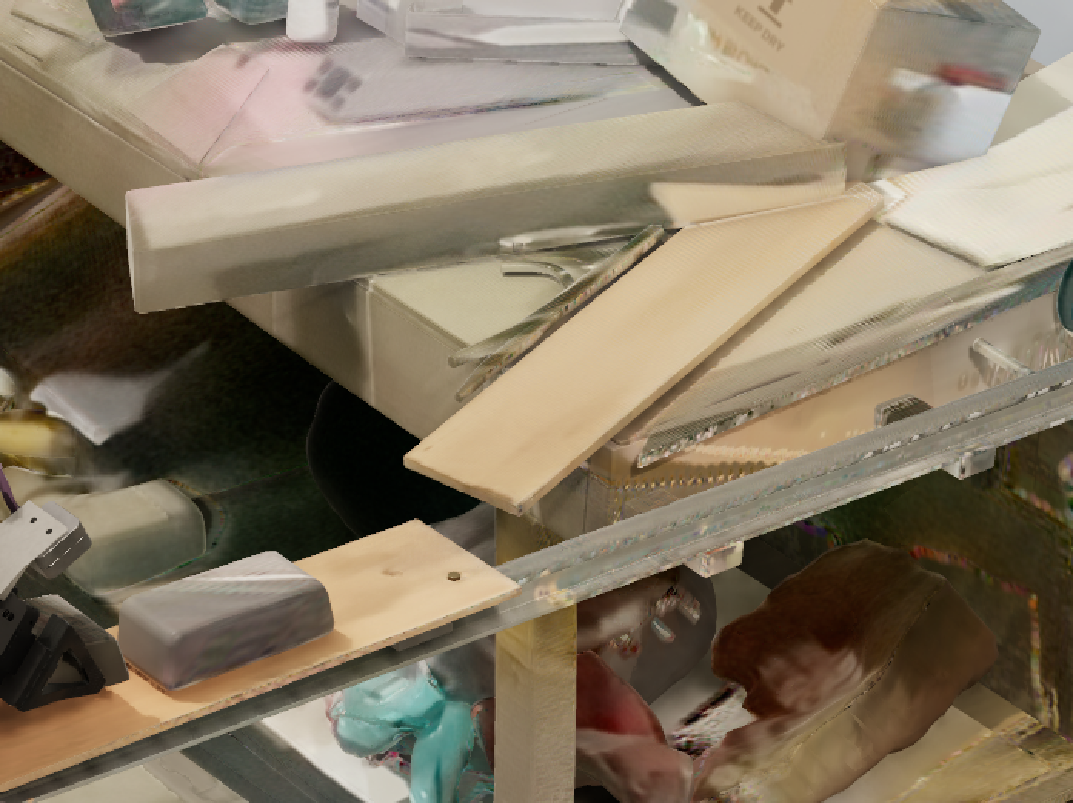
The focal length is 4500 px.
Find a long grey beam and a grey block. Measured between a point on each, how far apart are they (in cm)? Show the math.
Long grey beam: pixel (324, 233), depth ≈ 372.6 cm
Grey block: pixel (227, 616), depth ≈ 320.5 cm
Offset across the image ≈ 30.4 cm
Depth offset = 372.6 − 320.5 = 52.1 cm
Distance = √(offset across the image² + depth offset²) = √(30.4² + 52.1²) = 60.3 cm
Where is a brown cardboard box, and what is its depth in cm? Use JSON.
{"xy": [759, 16], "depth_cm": 395.8}
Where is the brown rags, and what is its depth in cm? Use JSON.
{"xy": [836, 688], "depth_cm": 428.0}
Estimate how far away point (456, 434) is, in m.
3.53
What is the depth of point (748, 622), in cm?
435.4
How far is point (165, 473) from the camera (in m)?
4.66
